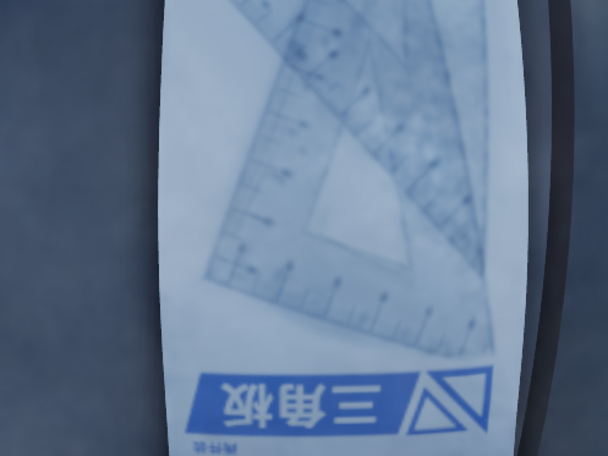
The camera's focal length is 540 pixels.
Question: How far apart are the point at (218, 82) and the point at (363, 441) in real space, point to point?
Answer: 3.2 inches

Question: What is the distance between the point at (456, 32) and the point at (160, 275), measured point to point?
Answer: 3.1 inches

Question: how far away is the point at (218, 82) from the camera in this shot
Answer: 4.0 inches

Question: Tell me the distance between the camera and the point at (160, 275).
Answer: 4.1 inches

